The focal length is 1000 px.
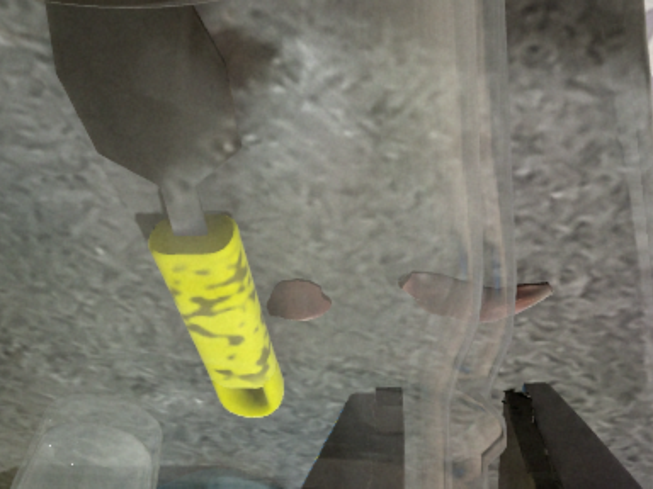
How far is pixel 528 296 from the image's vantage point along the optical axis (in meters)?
0.324

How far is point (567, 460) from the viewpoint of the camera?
0.261 feet

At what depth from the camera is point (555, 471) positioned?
77 millimetres

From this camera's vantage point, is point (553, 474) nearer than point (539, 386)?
Yes

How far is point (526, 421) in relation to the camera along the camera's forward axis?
88 mm

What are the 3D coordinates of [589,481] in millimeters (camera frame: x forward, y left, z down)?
(75, -20, 18)

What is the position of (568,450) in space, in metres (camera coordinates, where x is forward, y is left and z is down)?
(0.081, -0.020, 0.017)

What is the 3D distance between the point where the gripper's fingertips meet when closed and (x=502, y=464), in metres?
0.006

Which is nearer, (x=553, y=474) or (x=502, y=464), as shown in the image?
(x=553, y=474)

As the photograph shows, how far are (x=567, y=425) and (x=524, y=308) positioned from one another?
247mm

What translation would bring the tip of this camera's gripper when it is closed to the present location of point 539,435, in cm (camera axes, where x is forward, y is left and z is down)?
(-1.6, -0.6, -0.3)

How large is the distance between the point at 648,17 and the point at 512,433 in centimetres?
57.1

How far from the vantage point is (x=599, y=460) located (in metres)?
0.079

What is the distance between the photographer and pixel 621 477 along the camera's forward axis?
7.6 centimetres

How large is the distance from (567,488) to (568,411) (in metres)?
0.017

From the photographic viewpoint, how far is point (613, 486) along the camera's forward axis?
0.074 metres

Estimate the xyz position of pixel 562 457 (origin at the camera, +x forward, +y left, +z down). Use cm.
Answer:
(8.0, -1.9, 1.7)

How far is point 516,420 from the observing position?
0.088 metres

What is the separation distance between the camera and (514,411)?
0.090 meters
